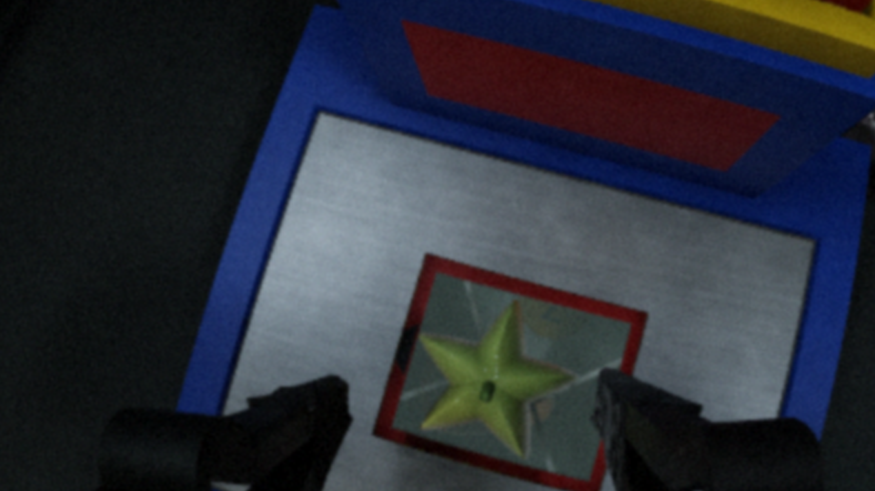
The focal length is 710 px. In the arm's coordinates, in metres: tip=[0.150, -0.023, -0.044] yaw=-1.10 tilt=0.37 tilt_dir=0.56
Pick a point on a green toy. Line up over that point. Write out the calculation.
Green toy: pixel (507, 381)
Where the gripper would land: (475, 393)
Error right in the picture ≈ 0.009 m
Error up in the picture ≈ 0.004 m
Picture right, in the arm's axes = (cos(yaw), sin(yaw)) = (cos(-1.10), sin(-1.10)) = (0.454, -0.891)
Picture up, in the arm's axes = (-sin(yaw), cos(yaw)) = (0.891, 0.454)
Move = error right × picture right + error up × picture up = 0.009 × (0.454, -0.891) + 0.004 × (0.891, 0.454) = (0.008, -0.006) m
New position = tip + move = (0.150, -0.023) + (0.008, -0.006) = (0.158, -0.029) m
Length of the move = √(0.008² + (-0.006)²) = 0.010 m
Lined up before moving (within 0.02 m)? 0.010 < 0.02, so yes
